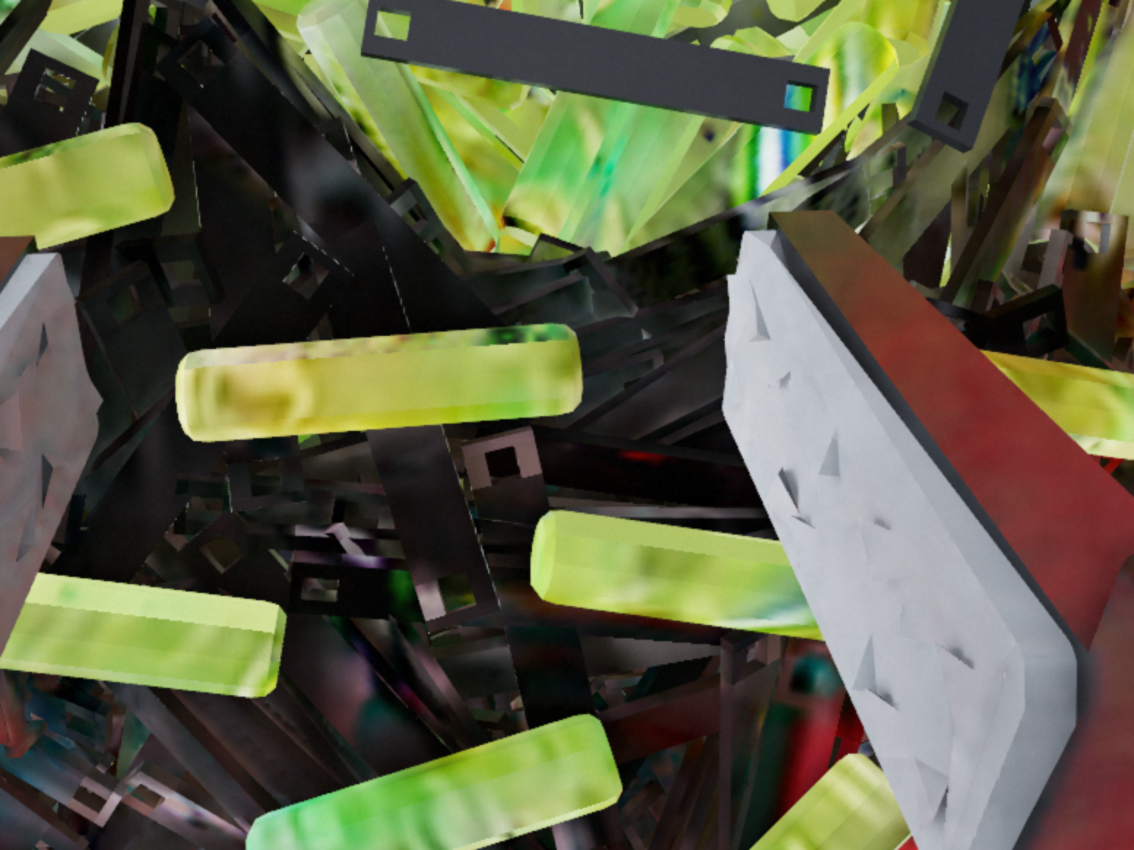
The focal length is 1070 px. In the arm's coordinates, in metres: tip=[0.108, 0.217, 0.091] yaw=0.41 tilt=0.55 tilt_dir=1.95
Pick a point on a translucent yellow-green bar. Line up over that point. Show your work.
Translucent yellow-green bar: at (487, 358)
Going straight down, the gripper lands at: (410, 340)
Error right in the picture ≈ 0.008 m
Error up in the picture ≈ -0.002 m
Picture right, in the arm's axes = (cos(yaw), sin(yaw)) = (cos(0.41), sin(0.41)) = (0.917, 0.399)
Picture up, in the arm's axes = (-sin(yaw), cos(yaw)) = (-0.399, 0.917)
Move = error right × picture right + error up × picture up = 0.008 × (0.917, 0.399) + (-0.002) × (-0.399, 0.917) = (0.008, 0.001) m
Target = tip + move = (0.108, 0.217) + (0.008, 0.001) = (0.116, 0.218) m
Distance to move = √(0.008² + 0.001²) = 0.008 m
Lined up to begin with (within 0.02 m)? 0.008 < 0.02, so yes
